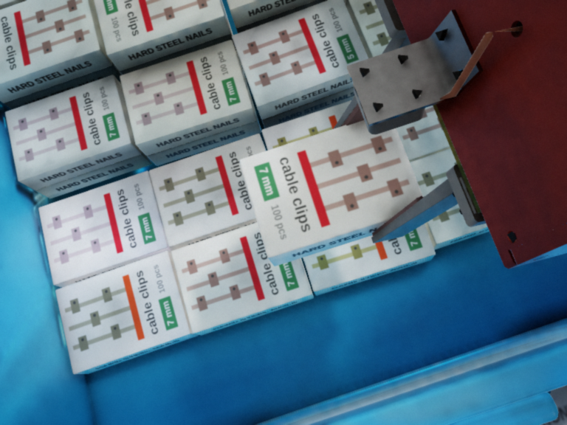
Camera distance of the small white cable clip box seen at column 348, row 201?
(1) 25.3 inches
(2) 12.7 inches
2
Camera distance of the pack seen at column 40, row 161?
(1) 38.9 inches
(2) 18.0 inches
2
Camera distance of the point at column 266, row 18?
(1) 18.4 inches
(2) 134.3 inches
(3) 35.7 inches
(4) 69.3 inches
1
